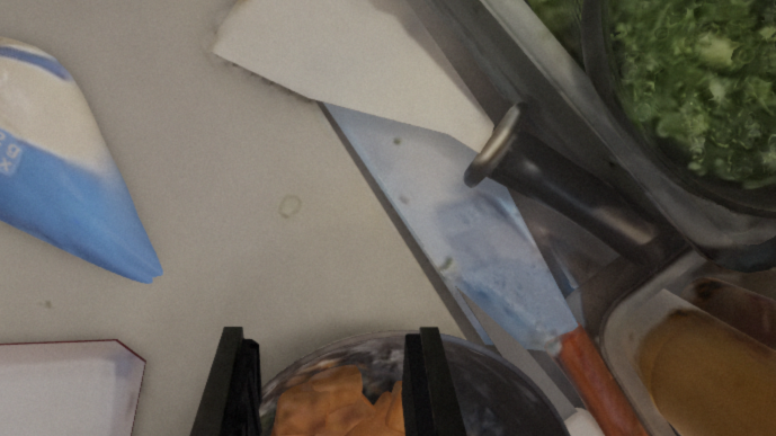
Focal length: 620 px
**Is the surface at (x=547, y=24) positioned to the left or right of the gripper in this frame?**
right

**how far is the surface at (x=547, y=24) off the gripper line vertically in the hand cam
Report lengths in cm.**
2.2cm up

**how far ahead of the gripper tips is the surface at (x=547, y=24) along its axis
Report lengths in cm.**
18.6cm

